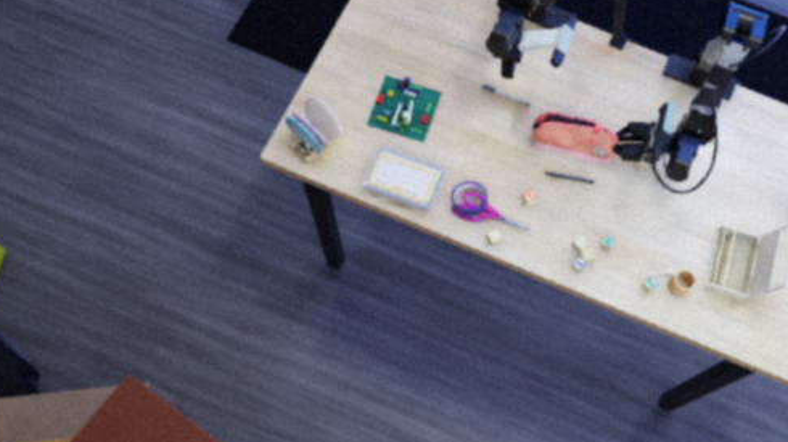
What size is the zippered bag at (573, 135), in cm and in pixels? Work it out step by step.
Physical size: about 21.8 cm
Opposite edges: (532, 125), (612, 145)
Size in the image = sqrt((612 - 532)^2 + (145 - 125)^2) = 82 px
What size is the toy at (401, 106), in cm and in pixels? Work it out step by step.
Physical size: about 15.3 cm
Opposite edges: (378, 98), (432, 117)
Size in the image = sqrt((432 - 378)^2 + (117 - 98)^2) = 57 px
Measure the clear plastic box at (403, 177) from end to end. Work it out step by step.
Physical size: about 19.2 cm
Opposite edges: (368, 164), (438, 190)
Size in the image = sqrt((438 - 368)^2 + (190 - 164)^2) = 75 px
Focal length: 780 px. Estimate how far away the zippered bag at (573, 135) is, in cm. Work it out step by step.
Depth = focal length * physical size / size in the image = 780 * 21.8 / 82 = 207.4 cm
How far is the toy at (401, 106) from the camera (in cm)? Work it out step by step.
Depth = focal length * physical size / size in the image = 780 * 15.3 / 57 = 209.4 cm
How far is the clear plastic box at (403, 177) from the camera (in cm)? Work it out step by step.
Depth = focal length * physical size / size in the image = 780 * 19.2 / 75 = 199.7 cm
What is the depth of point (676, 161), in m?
1.875
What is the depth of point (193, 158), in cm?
298.4
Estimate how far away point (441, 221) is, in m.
2.008
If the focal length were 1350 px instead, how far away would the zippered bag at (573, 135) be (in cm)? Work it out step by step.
Depth = focal length * physical size / size in the image = 1350 * 21.8 / 82 = 358.9 cm
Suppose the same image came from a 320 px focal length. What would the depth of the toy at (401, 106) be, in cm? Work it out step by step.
Depth = focal length * physical size / size in the image = 320 * 15.3 / 57 = 85.9 cm
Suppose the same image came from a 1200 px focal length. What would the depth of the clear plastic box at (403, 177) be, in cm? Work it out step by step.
Depth = focal length * physical size / size in the image = 1200 * 19.2 / 75 = 307.2 cm
